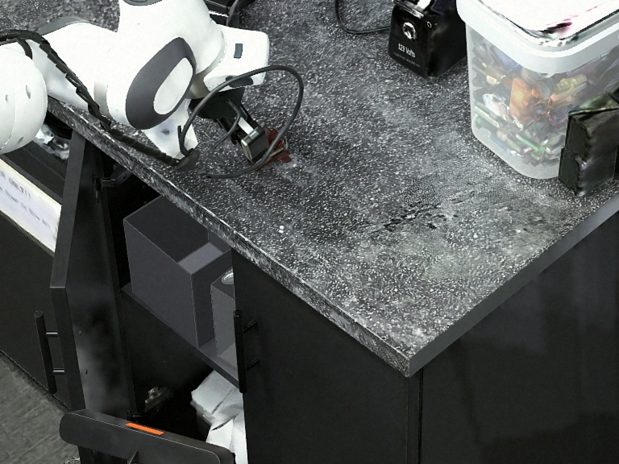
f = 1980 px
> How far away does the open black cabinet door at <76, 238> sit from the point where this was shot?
Roughly 253 centimeters from the viewpoint.
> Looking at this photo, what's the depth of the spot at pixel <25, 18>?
274 centimeters, roughly.
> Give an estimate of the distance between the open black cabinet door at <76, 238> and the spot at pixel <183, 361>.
They're about 63 centimeters apart.
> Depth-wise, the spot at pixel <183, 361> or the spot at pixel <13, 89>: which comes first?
The spot at pixel <13, 89>, by the look of it.
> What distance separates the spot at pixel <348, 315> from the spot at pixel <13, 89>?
That's roughly 55 centimeters.
